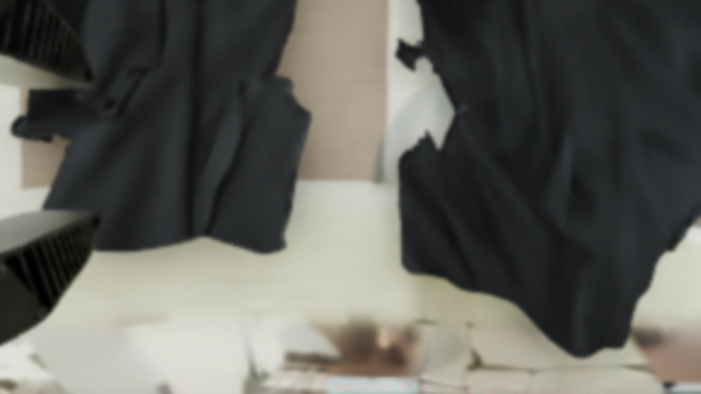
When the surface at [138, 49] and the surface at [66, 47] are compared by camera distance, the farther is the surface at [138, 49].
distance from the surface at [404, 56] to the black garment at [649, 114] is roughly 12.5 centimeters
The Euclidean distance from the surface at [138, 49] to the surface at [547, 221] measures 24.1 centimeters.
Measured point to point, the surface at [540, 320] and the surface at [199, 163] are 19.9 centimeters apart.
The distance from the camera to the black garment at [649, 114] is 28.4 centimeters.
